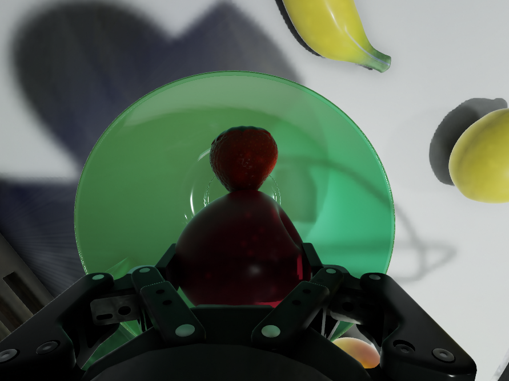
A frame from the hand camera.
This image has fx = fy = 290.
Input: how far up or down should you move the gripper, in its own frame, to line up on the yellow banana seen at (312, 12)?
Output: It's 14.0 cm up.
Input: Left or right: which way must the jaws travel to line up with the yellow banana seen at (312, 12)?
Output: Right, that's it.
